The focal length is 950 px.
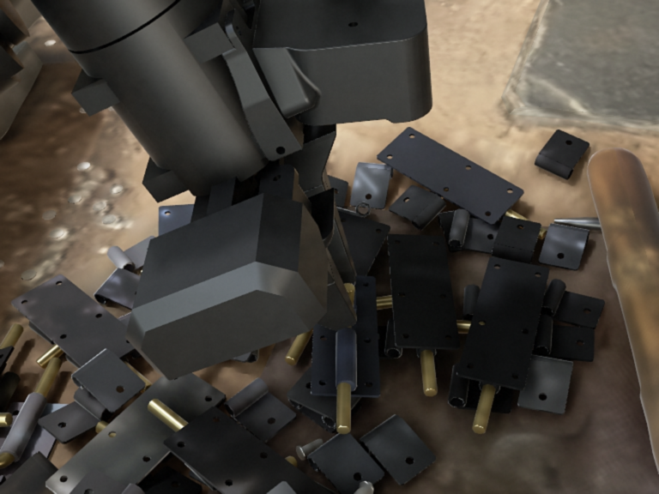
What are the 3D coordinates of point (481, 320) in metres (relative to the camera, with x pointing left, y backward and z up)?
(-0.067, -0.414, -0.032)

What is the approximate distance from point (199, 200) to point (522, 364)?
0.15 metres

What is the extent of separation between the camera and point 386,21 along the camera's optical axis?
1.014 feet

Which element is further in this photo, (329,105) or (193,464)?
(193,464)

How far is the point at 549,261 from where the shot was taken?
45.3 centimetres

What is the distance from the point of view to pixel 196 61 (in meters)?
0.30

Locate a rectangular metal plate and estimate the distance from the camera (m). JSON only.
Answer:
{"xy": [510, 306], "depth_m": 0.419}

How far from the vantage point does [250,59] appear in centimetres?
30.3

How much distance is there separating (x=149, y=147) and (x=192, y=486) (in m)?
0.14

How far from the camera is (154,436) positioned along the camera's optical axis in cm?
38.2

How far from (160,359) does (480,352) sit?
157 mm

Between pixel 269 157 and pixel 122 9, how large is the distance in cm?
6.8

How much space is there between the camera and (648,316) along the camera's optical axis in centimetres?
38.6

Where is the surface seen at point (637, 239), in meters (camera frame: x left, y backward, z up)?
(-0.136, -0.418, 0.003)

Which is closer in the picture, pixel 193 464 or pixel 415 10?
pixel 415 10

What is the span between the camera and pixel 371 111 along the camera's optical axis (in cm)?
31.5

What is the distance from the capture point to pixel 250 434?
0.37 m

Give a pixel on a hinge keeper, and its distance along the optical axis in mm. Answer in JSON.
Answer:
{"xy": [573, 313], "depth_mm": 426}

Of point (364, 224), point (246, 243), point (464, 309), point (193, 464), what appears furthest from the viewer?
point (364, 224)
